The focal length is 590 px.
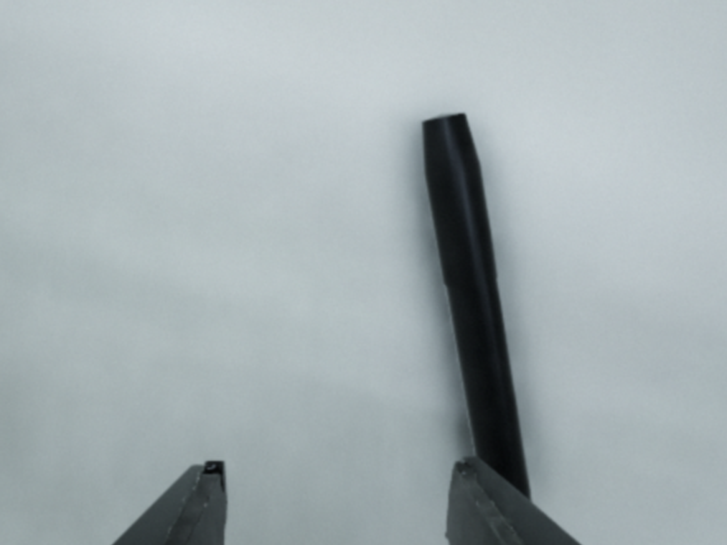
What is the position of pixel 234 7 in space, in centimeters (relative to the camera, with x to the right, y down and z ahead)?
(-3.1, -6.5, 14.0)

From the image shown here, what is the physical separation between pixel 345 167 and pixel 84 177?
0.066m

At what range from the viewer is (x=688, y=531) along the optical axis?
0.589 feet

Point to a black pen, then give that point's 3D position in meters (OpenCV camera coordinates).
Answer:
(485,331), at (0.029, 0.014, 0.146)

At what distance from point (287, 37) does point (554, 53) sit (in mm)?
67

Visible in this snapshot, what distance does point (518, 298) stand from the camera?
0.161m

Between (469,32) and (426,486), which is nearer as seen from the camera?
(469,32)

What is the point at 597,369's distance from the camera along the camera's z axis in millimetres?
167

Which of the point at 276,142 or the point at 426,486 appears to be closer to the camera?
the point at 276,142

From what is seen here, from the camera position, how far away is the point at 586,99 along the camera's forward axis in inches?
5.95

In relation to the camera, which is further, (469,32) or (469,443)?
(469,443)

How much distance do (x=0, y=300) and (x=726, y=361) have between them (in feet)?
0.642

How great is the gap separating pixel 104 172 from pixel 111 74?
2.4 cm

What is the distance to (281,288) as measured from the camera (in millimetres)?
155

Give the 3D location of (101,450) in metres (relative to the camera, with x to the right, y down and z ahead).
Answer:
(-0.072, 0.048, 0.161)

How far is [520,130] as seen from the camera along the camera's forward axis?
0.151 metres

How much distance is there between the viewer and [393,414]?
0.165 meters

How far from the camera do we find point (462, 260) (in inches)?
5.60
